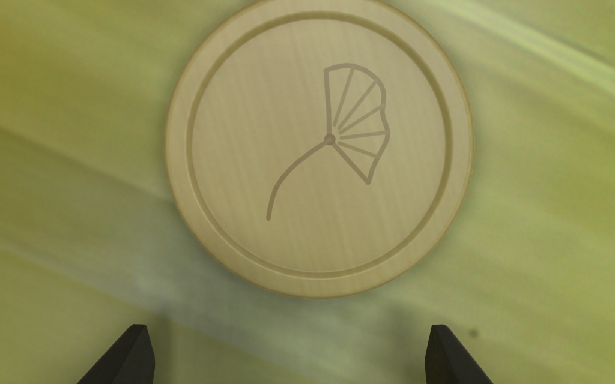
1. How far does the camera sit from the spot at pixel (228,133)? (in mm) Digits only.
138
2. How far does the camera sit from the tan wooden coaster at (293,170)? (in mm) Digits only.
140
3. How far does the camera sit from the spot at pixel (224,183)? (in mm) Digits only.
140
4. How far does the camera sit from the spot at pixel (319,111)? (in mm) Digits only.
138
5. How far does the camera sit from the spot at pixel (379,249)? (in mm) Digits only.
142
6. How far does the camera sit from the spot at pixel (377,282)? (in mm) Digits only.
142
